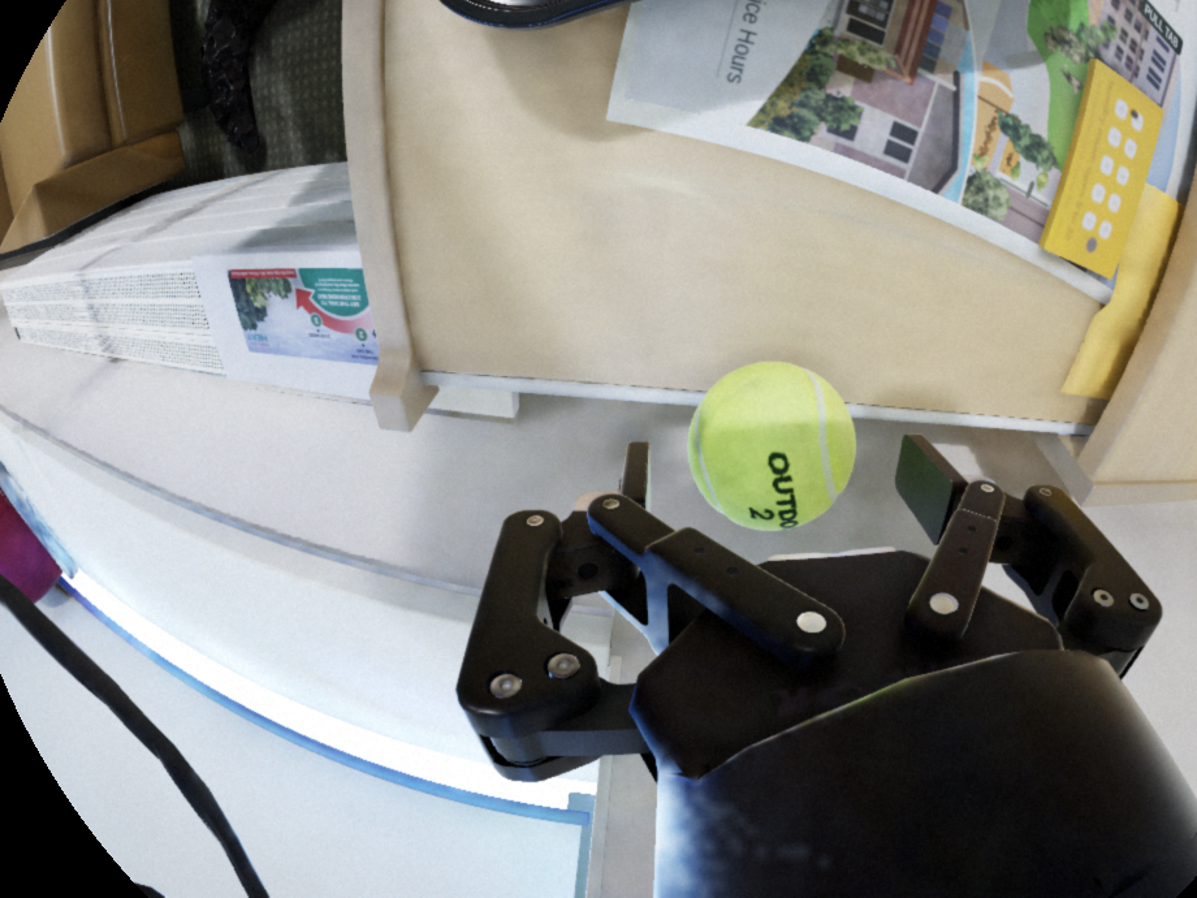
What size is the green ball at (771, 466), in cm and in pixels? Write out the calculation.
True span ≈ 6.2 cm
Edges: (771, 361), (771, 530)
Span in pixels = 530 - 361 = 169 px
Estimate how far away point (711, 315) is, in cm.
19.7
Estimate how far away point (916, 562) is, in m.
0.092
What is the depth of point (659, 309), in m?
0.196
